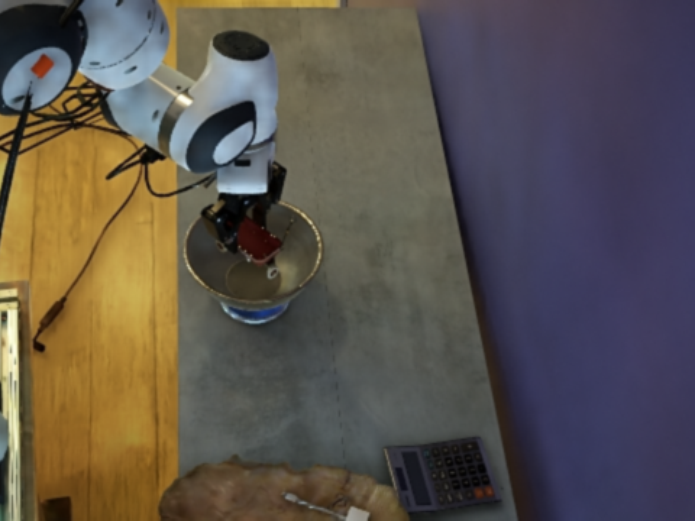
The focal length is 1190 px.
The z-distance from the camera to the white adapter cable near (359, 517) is 1.5 m.
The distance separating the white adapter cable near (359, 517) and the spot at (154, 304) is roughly 1.3 m.
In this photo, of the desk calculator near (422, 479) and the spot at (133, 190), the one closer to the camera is the desk calculator near (422, 479).
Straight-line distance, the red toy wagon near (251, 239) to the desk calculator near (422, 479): 0.4 m.
